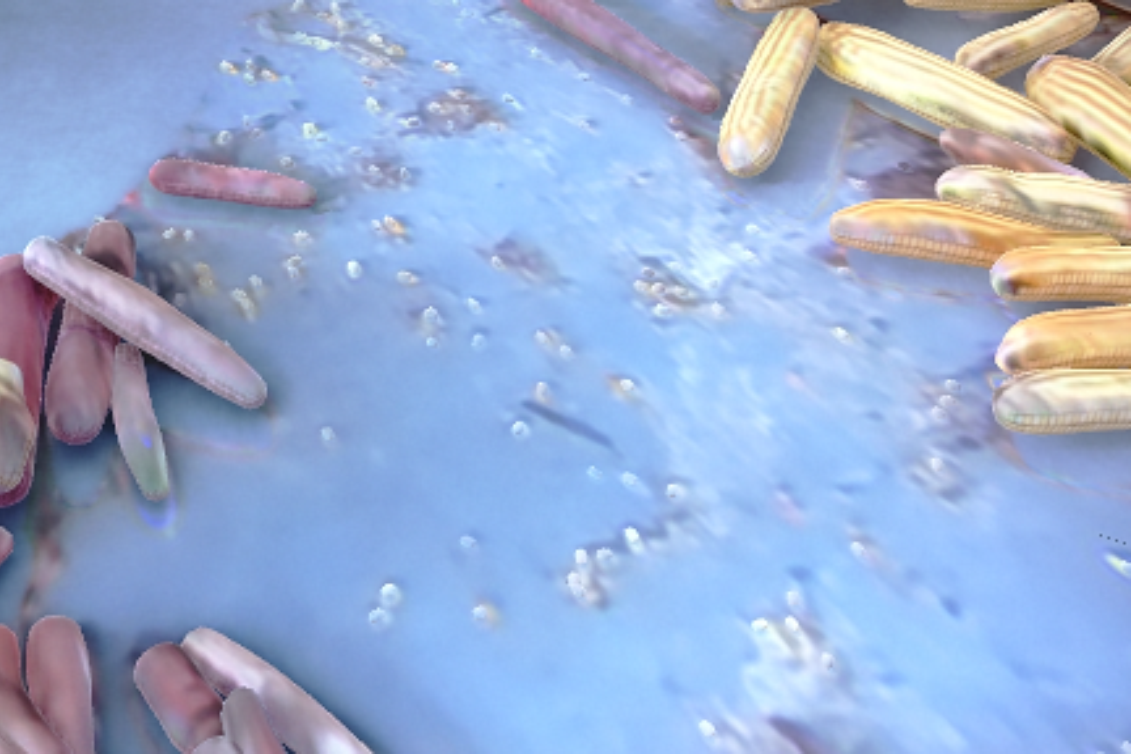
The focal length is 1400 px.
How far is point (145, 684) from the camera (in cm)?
72.8
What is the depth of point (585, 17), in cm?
107.1
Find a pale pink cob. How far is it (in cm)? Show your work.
Location: (87, 291)
Opposite edges: (26, 248), (266, 392)
Apparent size = sqrt((266 - 26)**2 + (392 - 248)**2) = 280 px
True size ~ 16.9 cm
Depth = focal length * true size / apparent size = 1400 * 16.9 / 280 = 84.5 cm
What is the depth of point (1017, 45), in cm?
107.0
